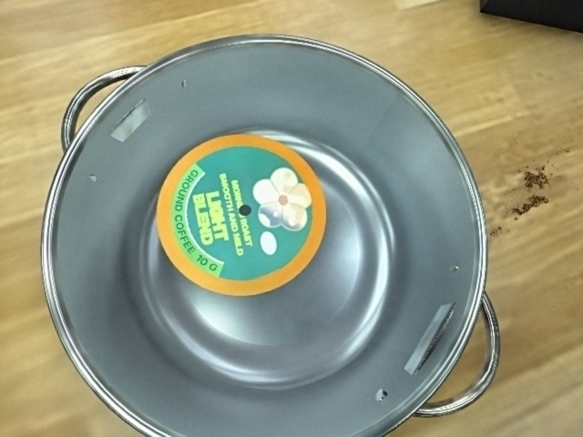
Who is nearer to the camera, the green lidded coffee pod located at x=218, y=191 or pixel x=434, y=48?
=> The green lidded coffee pod located at x=218, y=191 is nearer.
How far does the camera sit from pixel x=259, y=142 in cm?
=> That's 11.0 centimeters.
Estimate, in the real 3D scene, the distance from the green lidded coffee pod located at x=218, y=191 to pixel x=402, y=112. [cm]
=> 6.7 centimeters or so.
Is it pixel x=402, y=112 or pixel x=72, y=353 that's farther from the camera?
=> Pixel x=402, y=112, by depth.
